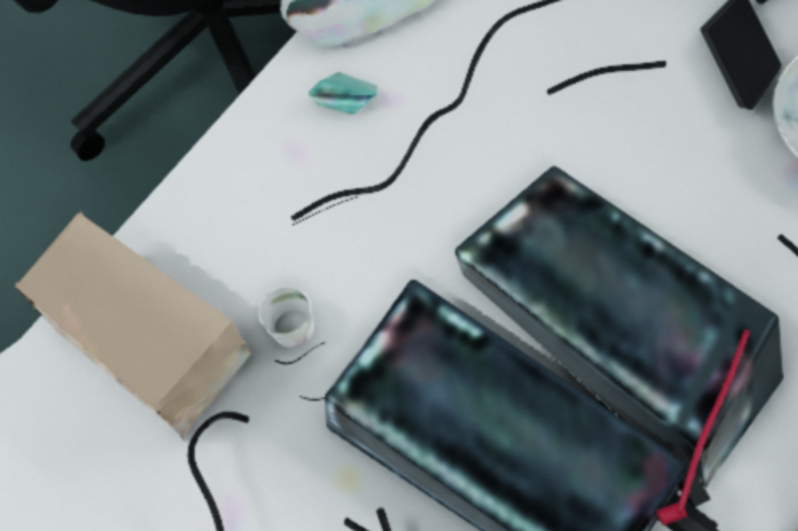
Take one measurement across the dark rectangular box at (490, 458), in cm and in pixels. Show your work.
True span ≈ 13.4 cm
Opposite edges: (454, 513), (550, 371)
Span in pixels = sqrt((550 - 454)^2 + (513 - 371)^2) = 171 px
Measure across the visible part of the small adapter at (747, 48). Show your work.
True span ≈ 4.9 cm
Opposite edges: (717, 64), (768, 39)
Span in pixels = sqrt((768 - 717)^2 + (64 - 39)^2) = 57 px
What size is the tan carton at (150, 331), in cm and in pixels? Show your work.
True span ≈ 18.9 cm
Opposite edges: (49, 246), (220, 390)
Span in pixels = sqrt((220 - 49)^2 + (390 - 246)^2) = 224 px
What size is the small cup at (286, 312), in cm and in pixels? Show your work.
True span ≈ 5.2 cm
Opposite edges: (286, 286), (286, 347)
Span in pixels = 347 - 286 = 61 px
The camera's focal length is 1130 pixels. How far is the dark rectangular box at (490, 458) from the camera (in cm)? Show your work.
Distance = focal length * true span / span in pixels = 1130 * 13.4 / 171 = 88.5 cm
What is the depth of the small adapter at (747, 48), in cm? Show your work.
Distance = focal length * true span / span in pixels = 1130 * 4.9 / 57 = 97.1 cm
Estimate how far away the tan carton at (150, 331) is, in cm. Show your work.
Distance = focal length * true span / span in pixels = 1130 * 18.9 / 224 = 95.3 cm
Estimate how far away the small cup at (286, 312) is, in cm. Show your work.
Distance = focal length * true span / span in pixels = 1130 * 5.2 / 61 = 96.3 cm
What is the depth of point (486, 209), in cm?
102.0
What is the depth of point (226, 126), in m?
1.110
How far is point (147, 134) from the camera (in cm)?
201.3
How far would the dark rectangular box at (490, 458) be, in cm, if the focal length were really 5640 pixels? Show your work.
Distance = focal length * true span / span in pixels = 5640 * 13.4 / 171 = 442.0 cm
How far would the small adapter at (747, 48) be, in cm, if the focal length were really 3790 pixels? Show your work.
Distance = focal length * true span / span in pixels = 3790 * 4.9 / 57 = 325.8 cm
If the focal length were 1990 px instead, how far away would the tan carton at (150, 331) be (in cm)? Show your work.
Distance = focal length * true span / span in pixels = 1990 * 18.9 / 224 = 167.9 cm
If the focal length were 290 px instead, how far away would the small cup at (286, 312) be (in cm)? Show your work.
Distance = focal length * true span / span in pixels = 290 * 5.2 / 61 = 24.7 cm
